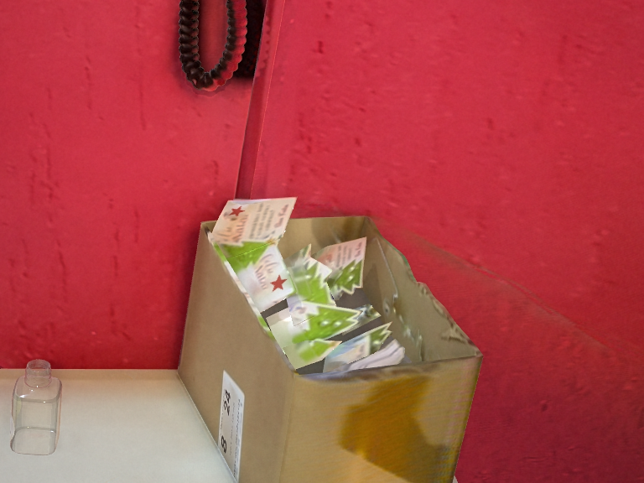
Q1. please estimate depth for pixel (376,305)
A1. 81.4 cm

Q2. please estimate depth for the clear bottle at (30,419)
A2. 71.4 cm

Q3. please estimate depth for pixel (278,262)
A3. 75.8 cm

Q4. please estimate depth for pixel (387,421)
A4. 67.6 cm

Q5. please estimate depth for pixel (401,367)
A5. 66.0 cm

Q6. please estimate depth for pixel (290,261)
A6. 78.7 cm

